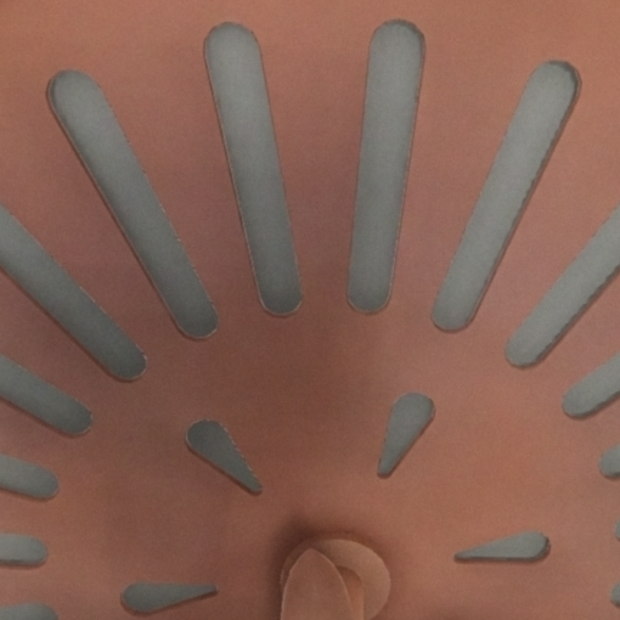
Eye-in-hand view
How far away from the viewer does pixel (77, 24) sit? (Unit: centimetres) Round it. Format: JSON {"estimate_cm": 11}
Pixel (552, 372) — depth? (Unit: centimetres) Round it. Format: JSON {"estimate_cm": 12}
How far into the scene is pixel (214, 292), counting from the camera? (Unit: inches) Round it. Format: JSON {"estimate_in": 5}
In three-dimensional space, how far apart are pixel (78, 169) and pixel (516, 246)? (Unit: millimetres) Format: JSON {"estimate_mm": 46}
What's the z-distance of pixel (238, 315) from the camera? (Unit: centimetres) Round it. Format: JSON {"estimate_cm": 12}
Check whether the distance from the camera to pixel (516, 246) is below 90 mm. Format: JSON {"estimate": false}
